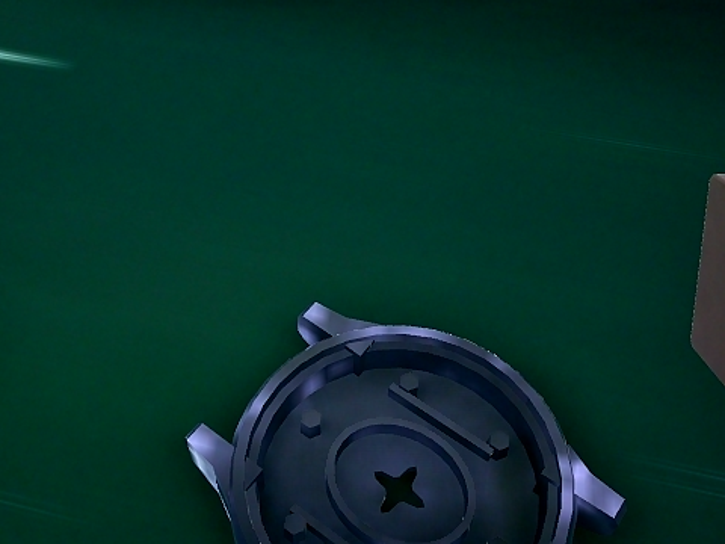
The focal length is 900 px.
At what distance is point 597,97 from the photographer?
182mm

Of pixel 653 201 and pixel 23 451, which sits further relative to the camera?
pixel 653 201

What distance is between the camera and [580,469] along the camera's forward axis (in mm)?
125

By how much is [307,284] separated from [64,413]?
0.149 feet

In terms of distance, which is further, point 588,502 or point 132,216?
point 132,216

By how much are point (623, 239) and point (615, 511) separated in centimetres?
5.6

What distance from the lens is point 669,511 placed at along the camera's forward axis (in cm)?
13.2

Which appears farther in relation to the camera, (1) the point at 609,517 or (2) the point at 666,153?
(2) the point at 666,153

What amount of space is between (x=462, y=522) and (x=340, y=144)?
0.266 ft

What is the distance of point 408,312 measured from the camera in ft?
0.502

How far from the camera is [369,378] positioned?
14.0 centimetres

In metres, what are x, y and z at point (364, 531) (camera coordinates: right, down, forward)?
(0.000, 0.035, 0.123)

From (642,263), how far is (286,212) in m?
0.064

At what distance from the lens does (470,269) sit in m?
0.158

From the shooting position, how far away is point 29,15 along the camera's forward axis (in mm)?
201

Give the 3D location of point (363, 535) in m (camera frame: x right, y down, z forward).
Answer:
(0.000, 0.036, 0.123)

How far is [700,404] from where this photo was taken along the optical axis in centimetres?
14.2
